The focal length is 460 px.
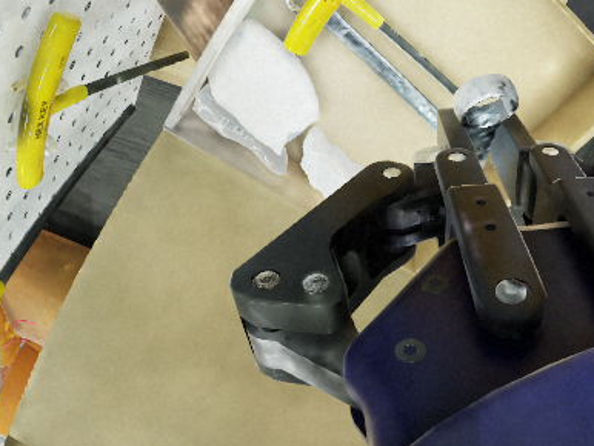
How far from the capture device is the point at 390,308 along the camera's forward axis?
0.269 feet

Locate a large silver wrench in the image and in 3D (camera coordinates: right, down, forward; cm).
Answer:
(356, 39), at (3.9, -12.5, 29.7)

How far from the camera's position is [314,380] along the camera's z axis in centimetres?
8.7

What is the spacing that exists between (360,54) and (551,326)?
0.271 metres

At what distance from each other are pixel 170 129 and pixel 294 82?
9.6cm

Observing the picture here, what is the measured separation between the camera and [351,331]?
0.087 m

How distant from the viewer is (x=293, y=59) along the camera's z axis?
303 millimetres

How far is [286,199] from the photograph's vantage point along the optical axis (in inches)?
13.81

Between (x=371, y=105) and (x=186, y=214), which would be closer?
(x=186, y=214)

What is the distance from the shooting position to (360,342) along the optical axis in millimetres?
77

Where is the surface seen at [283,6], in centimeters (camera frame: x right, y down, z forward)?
(-1.2, -14.8, 29.5)

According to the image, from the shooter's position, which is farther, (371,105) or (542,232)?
(371,105)

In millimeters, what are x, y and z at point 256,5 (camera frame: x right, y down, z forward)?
(-32, -150, 297)

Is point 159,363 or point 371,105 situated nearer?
point 159,363

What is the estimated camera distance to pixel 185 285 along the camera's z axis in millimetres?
292

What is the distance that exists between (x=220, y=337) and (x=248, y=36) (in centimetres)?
19.7

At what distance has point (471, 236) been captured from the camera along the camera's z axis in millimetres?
83

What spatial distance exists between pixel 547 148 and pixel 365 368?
0.085 meters
